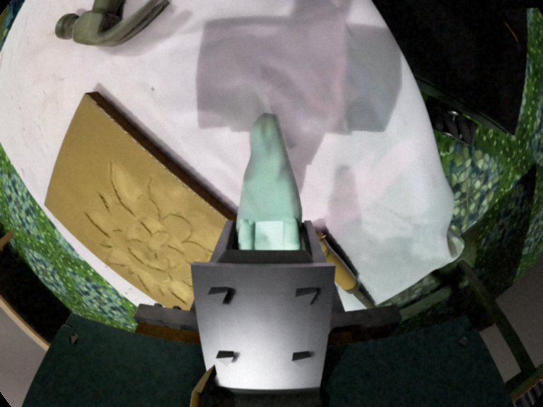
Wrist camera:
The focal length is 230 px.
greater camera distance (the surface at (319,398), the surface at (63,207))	the surface at (63,207)
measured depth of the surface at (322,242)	21cm
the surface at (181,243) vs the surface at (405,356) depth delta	16cm
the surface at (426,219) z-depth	22cm
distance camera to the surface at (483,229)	80cm
